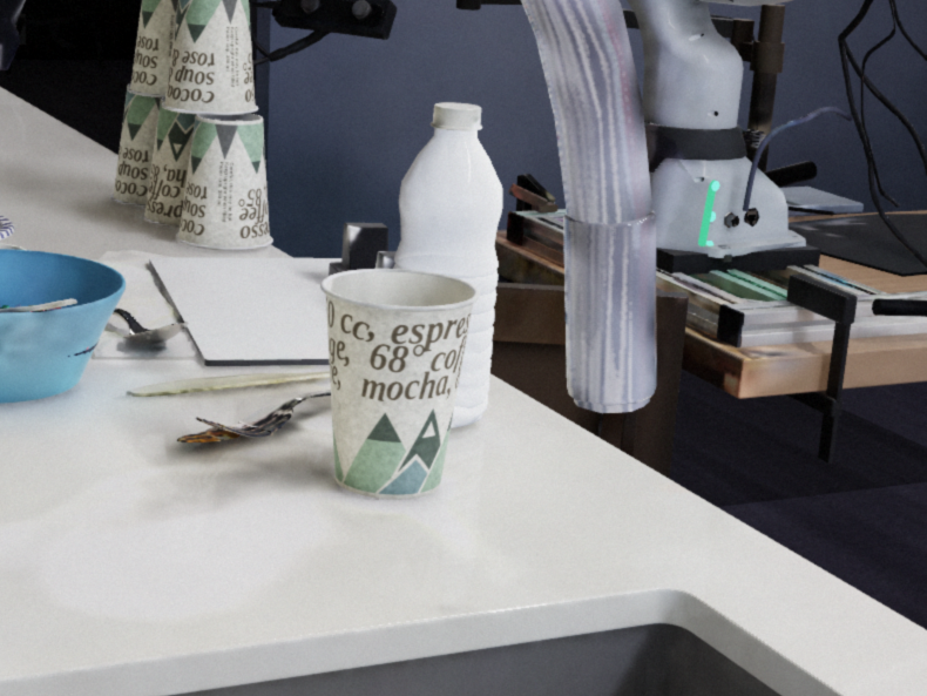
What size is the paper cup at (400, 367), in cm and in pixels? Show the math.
Physical size ≈ 13.5 cm
Opposite edges: (400, 268), (400, 498)
Size in pixels = 498 − 268 = 230 px
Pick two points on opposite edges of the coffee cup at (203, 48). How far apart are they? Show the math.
Physical size ≈ 7.2 cm
Opposite edges: (172, 48), (252, 48)
Size in pixels = 252 − 172 = 80 px
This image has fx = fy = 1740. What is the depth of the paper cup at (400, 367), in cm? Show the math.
Distance = focal length × physical size ÷ size in pixels = 1740 × 13.5 ÷ 230 = 102.1 cm
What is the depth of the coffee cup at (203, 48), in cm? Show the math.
Distance = focal length × physical size ÷ size in pixels = 1740 × 7.2 ÷ 80 = 156.6 cm
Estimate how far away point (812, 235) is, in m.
2.353
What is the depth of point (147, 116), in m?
1.713
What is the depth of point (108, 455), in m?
1.013
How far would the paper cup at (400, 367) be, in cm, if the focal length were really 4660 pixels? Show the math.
Distance = focal length × physical size ÷ size in pixels = 4660 × 13.5 ÷ 230 = 273.5 cm
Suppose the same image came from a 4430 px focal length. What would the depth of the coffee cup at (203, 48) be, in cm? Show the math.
Distance = focal length × physical size ÷ size in pixels = 4430 × 7.2 ÷ 80 = 398.7 cm
